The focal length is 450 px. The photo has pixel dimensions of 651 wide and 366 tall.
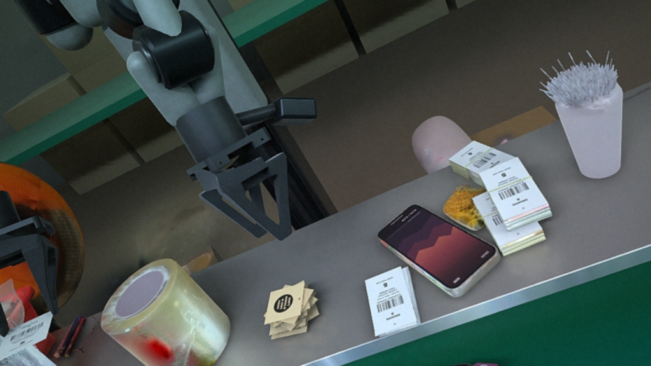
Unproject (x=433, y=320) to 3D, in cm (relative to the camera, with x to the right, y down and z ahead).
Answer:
(11.1, 14.1, 46.4)

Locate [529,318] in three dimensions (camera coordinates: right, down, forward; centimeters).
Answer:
(19.8, 13.2, 43.9)

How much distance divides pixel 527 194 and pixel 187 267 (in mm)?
1141

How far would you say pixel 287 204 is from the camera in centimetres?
43.0

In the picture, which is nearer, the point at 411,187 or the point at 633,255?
the point at 633,255

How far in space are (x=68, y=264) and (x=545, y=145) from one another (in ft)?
3.483

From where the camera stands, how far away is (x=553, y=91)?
1.553 feet

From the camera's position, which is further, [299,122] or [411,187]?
[411,187]

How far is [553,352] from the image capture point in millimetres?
405

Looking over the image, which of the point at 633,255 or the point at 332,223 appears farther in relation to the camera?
the point at 332,223

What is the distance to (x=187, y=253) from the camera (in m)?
2.292

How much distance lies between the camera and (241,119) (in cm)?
45.2

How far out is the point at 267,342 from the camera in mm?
545

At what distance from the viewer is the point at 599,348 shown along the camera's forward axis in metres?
0.390

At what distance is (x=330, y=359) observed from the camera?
0.490 m

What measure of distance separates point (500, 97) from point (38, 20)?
1.848 meters

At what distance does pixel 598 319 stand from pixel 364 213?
31.8 cm
